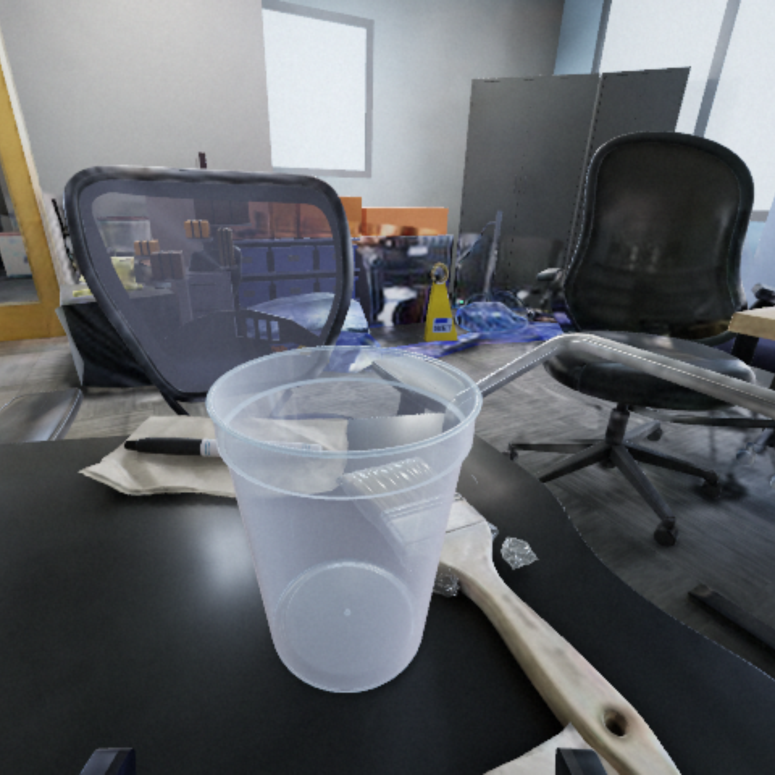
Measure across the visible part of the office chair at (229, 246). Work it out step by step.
True size ≈ 49.9 cm
Edges: (101, 309), (337, 194)
Apparent size = √((337 - 101)² + (309 - 194)²) = 263 px
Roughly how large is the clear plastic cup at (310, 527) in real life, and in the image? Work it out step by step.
True size ≈ 12.8 cm
Edges: (278, 655), (358, 345)
Apparent size = √((358 - 278)² + (655 - 345)²) = 320 px
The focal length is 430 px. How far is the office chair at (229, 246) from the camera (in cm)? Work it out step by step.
Distance = focal length × true size / apparent size = 430 × 49.9 / 263 = 81.6 cm
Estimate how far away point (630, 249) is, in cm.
146.4
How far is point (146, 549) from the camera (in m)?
0.23
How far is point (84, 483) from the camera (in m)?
0.29
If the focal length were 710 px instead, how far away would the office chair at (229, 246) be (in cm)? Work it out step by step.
Distance = focal length × true size / apparent size = 710 × 49.9 / 263 = 134.7 cm
